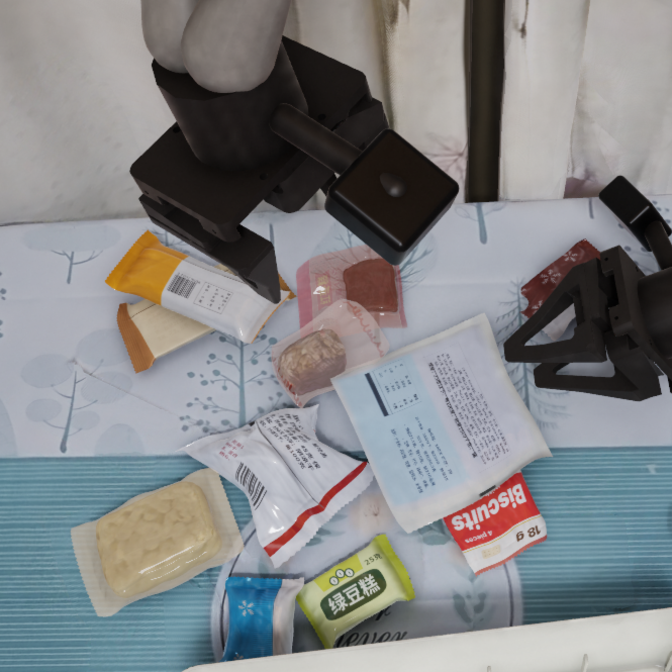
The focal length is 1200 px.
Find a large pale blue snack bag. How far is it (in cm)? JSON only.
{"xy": [480, 434], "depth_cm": 84.8}
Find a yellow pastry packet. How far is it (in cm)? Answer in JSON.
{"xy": [160, 522], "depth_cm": 81.9}
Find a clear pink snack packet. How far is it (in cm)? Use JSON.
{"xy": [366, 280], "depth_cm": 93.6}
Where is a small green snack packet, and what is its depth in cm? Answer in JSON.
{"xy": [321, 603], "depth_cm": 80.0}
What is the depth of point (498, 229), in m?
0.983
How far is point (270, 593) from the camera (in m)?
0.799
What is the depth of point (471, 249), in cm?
97.3
